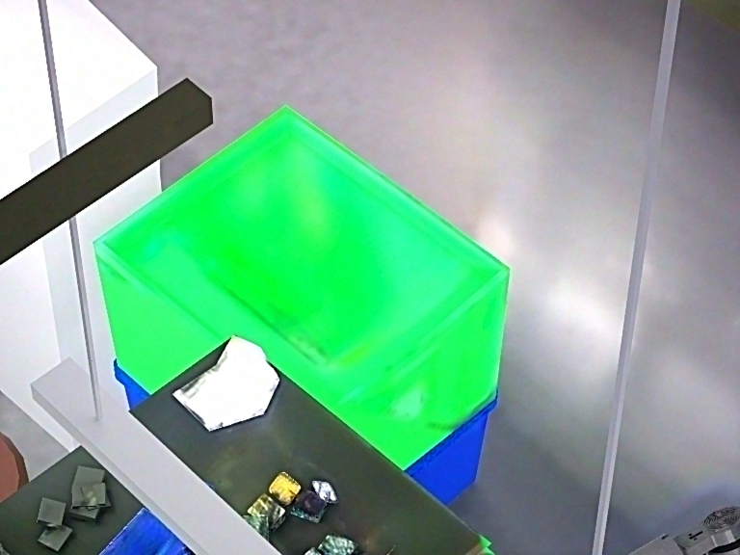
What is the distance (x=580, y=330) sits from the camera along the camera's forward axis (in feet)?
16.278

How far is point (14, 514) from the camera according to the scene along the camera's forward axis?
382.7 cm

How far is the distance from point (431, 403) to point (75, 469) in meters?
0.714

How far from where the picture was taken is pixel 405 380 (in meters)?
4.161

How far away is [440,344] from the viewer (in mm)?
4185

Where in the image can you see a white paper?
[251,380]

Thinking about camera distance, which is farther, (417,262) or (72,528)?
(417,262)

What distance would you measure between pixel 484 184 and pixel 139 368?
1.042 m

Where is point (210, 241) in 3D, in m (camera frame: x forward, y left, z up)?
(4.316, 0.276, 0.063)

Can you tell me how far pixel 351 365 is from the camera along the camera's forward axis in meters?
4.153

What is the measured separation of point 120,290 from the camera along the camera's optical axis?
4.296m

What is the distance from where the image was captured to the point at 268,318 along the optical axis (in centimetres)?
421.2

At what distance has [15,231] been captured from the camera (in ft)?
8.239

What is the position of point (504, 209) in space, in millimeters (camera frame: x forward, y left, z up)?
(5157, -278, 140)

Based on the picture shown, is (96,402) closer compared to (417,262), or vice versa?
(96,402)

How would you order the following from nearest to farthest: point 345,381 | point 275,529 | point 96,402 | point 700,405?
point 96,402
point 275,529
point 345,381
point 700,405

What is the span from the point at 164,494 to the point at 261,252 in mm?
1448

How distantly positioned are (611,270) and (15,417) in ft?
4.038
